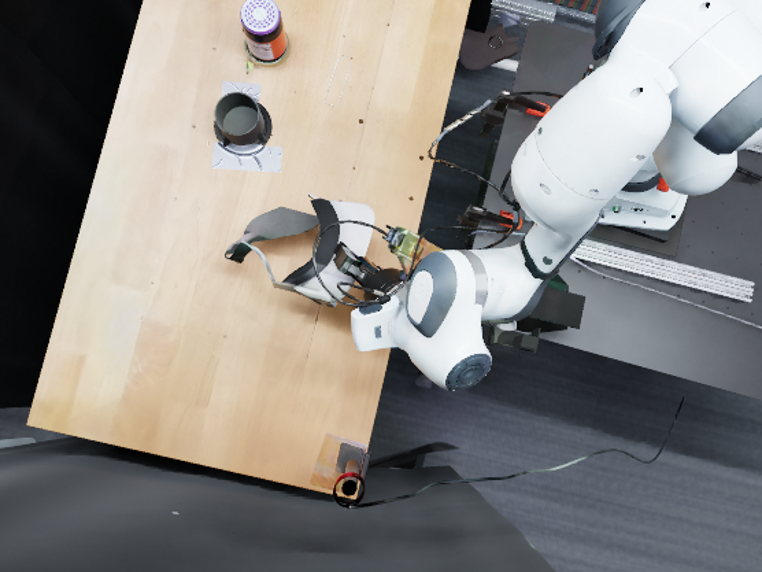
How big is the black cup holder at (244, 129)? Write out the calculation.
True size ≈ 10.1 cm
Opposite edges: (215, 119), (269, 117)
Size in the image = √((269 − 215)² + (119 − 117)²) = 54 px
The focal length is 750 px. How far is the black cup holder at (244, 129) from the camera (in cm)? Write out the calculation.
Depth = focal length × true size ÷ size in the image = 750 × 10.1 ÷ 54 = 140.3 cm
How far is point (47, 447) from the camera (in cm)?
159.5
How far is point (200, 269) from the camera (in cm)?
137.1
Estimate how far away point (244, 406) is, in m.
1.357
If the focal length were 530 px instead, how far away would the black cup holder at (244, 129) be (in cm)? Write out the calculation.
Depth = focal length × true size ÷ size in the image = 530 × 10.1 ÷ 54 = 99.1 cm
